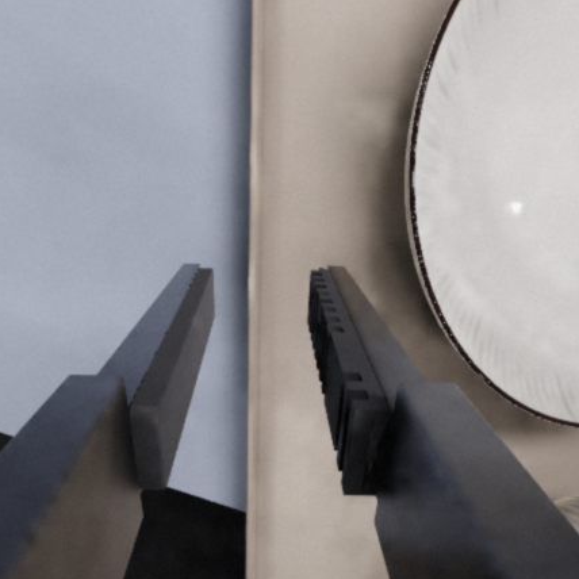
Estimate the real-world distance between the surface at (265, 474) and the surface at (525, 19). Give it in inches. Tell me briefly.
Taking depth into account, the surface at (265, 474) and the surface at (525, 19) are 7.2in apart.

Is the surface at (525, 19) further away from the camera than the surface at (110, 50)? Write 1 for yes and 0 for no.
1

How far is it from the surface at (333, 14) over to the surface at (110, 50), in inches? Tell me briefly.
The 3D distance between the surface at (333, 14) and the surface at (110, 50) comes to 2.9in.

